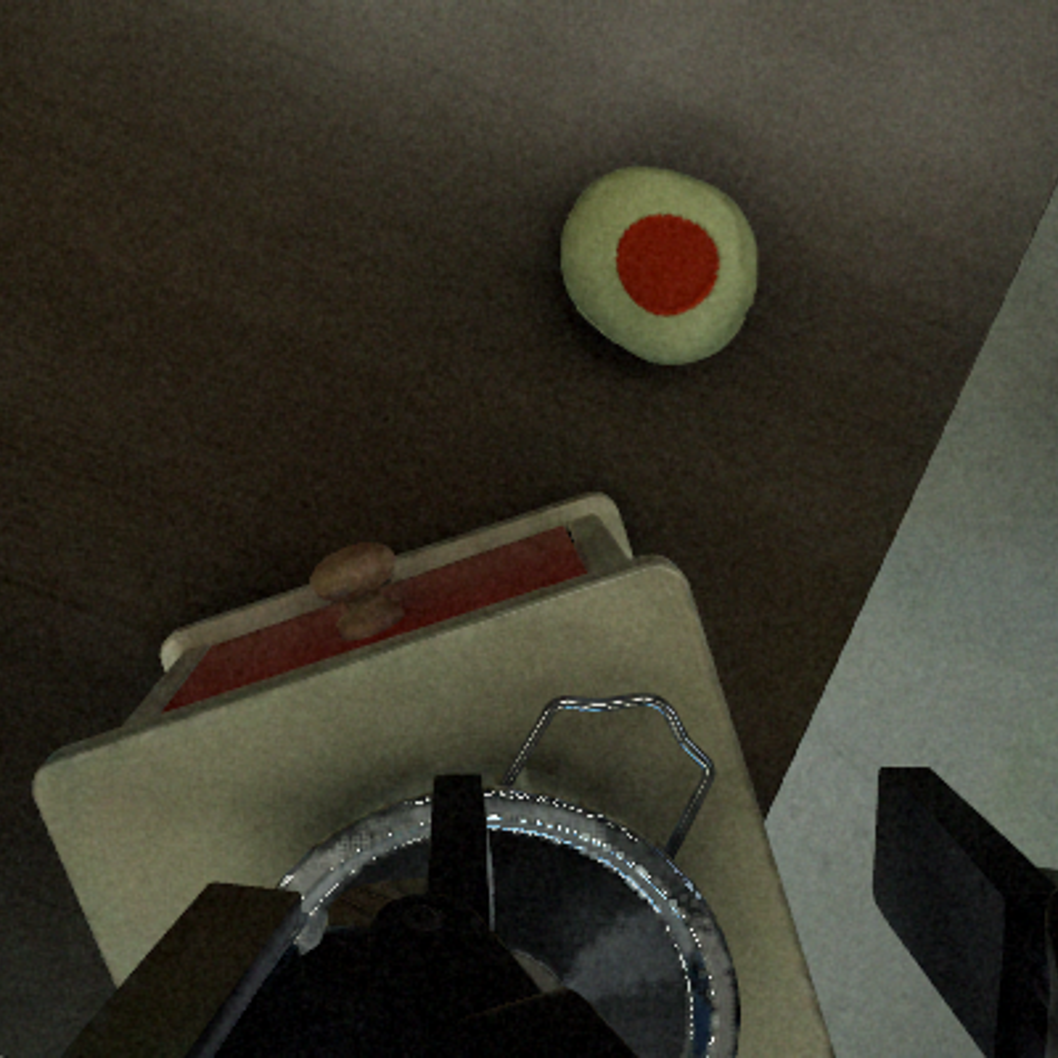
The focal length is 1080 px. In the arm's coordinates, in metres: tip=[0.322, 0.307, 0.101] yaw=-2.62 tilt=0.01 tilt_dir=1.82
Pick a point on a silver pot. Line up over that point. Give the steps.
Silver pot: pixel (403, 789)
Spot straight below the gripper: (612, 676)
Error right in the image ≈ -0.044 m
Error up in the image ≈ -0.020 m
Image right, in the arm's axes = (cos(yaw), sin(yaw)) = (cos(-2.62), sin(-2.62)) = (-0.867, -0.498)
Image up, in the arm's axes = (-sin(yaw), cos(yaw)) = (0.498, -0.867)
Move = error right × image right + error up × image up = -0.044 × (-0.867, -0.498) + (-0.020) × (0.498, -0.867) = (0.028, 0.039) m
New position = tip + move = (0.322, 0.307) + (0.028, 0.039) = (0.350, 0.346) m
Length of the move = √(0.028² + 0.039²) = 0.048 m
Lined up before moving (within 0.02 m)? 0.048 ≥ 0.02, so no
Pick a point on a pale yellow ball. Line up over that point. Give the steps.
Pale yellow ball: pixel (659, 236)
Spot straight below the gripper: (612, 676)
Error right in the image ≈ 0.022 m
Error up in the image ≈ 0.095 m
Image right, in the arm's axes = (cos(yaw), sin(yaw)) = (cos(-2.62), sin(-2.62)) = (-0.867, -0.498)
Image up, in the arm's axes = (-sin(yaw), cos(yaw)) = (0.498, -0.867)
Move = error right × image right + error up × image up = 0.022 × (-0.867, -0.498) + 0.095 × (0.498, -0.867) = (0.028, -0.093) m
New position = tip + move = (0.322, 0.307) + (0.028, -0.093) = (0.350, 0.214) m
Length of the move = √(0.028² + (-0.093)²) = 0.097 m
Lined up before moving (within 0.02 m)? 0.097 ≥ 0.02, so no
